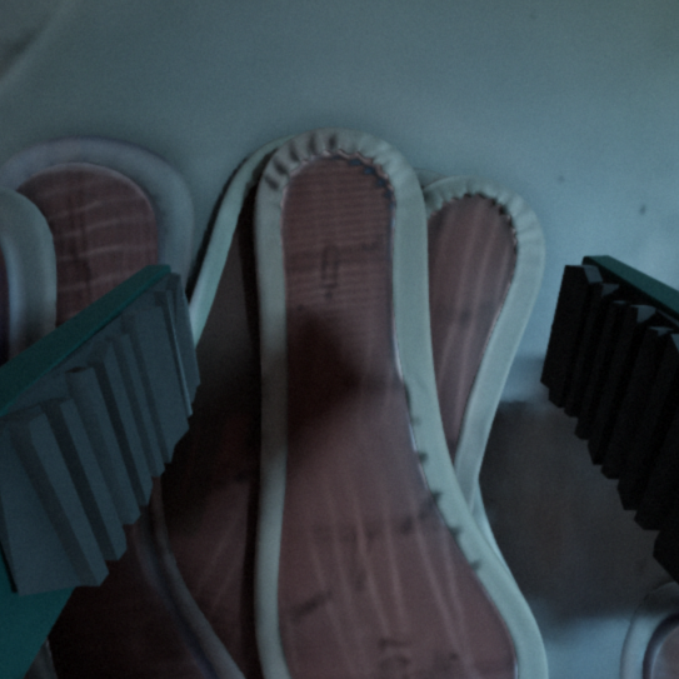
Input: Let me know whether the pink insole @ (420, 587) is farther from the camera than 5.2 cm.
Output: yep
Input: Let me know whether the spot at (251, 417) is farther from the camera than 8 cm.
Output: yep
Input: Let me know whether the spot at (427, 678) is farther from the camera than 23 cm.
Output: nope
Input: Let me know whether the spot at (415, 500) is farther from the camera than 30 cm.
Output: nope
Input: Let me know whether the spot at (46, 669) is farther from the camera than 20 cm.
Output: nope
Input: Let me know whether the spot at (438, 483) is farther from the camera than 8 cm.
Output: yep
